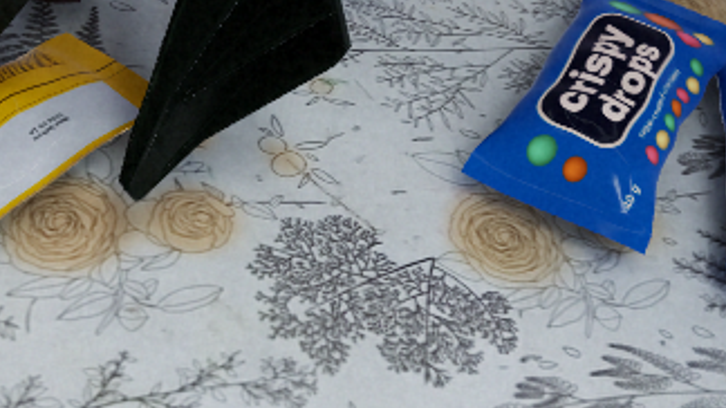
Q: What's the camera's distance to pixel (5,211)?
A. 12.1 inches
B. 18.5 inches
A: A
Q: Determine whether pixel (312,382) or the blue candy bag near (556,137) is closer to the camera.
A. the blue candy bag near (556,137)
B. pixel (312,382)
A: B
Q: distance camera pixel (469,133)
A. 15.2 inches
B. 5.1 inches
C. 8.8 inches
A: A
